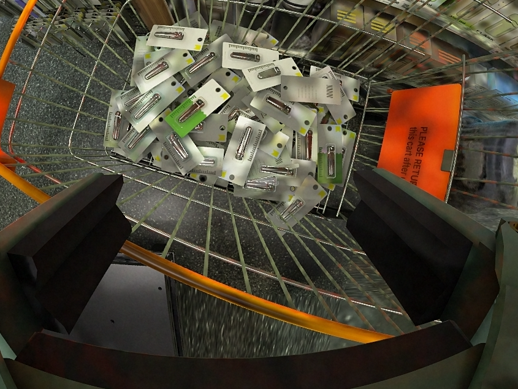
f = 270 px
Forward distance along the approach axis, fingertips to the packet seen at column 173, row 145? A rough figure will do. Answer: 38cm
Operator here: in the gripper camera, should I jog up or down to aim at the point at column 423, row 114? Answer: Up
Can you tell me the distance from the gripper's fingers to the wire shopping cart seen at column 427, row 141? A rough figure will do. Answer: 42cm
Depth estimate for the point at column 426, row 134, please. A rough figure will do. Answer: 38cm
Work out how far the point at column 423, row 114 is from the camera's viewpoint. A rough figure will do. Answer: 39cm
